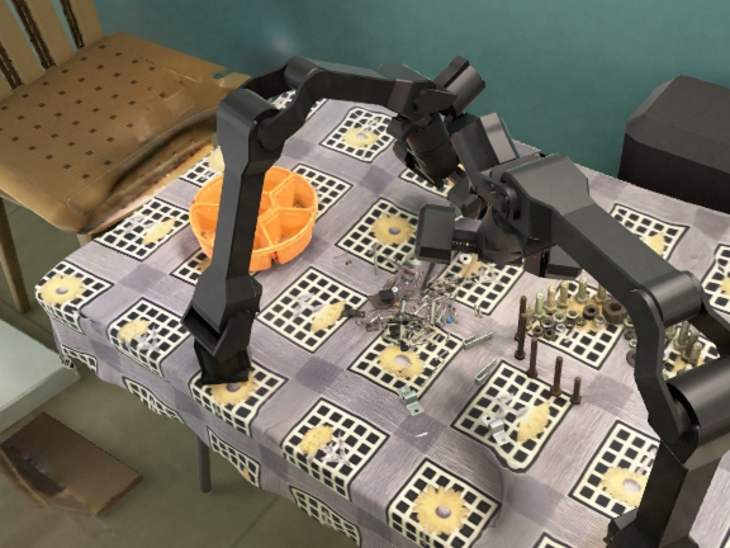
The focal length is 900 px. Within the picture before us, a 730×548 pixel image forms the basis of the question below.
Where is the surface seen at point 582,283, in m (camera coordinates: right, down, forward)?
(0.305, 0.013, 1.259)

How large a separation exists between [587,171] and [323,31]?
944 millimetres

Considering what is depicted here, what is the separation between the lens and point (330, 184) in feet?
4.942

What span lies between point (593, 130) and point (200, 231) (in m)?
0.885

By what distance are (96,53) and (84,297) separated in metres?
0.764

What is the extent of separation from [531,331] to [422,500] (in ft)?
1.011

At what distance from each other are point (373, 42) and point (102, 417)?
1055 mm

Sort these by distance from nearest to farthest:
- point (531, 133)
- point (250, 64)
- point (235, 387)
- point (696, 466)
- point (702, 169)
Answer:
point (696, 466) < point (235, 387) < point (702, 169) < point (531, 133) < point (250, 64)

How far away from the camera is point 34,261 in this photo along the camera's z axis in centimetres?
232.4

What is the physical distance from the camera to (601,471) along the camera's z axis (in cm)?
109.1

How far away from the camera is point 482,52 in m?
1.923

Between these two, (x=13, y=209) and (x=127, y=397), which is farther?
(x=13, y=209)

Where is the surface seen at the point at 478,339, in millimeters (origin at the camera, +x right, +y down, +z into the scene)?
(156, 90, 1235)

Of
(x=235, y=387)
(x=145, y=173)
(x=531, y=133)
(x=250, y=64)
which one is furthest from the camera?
(x=250, y=64)

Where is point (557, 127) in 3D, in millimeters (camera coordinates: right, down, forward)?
(410, -313, 1921)

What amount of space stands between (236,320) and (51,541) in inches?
34.92

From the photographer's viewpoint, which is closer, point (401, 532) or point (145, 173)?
point (401, 532)

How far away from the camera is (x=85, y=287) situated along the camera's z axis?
1.373 metres

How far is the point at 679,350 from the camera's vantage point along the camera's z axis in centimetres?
120.8

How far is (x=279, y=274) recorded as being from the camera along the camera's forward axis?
1367 mm

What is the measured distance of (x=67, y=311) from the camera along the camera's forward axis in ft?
4.407

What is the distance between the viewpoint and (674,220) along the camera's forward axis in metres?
1.394

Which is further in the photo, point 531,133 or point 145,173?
point 531,133
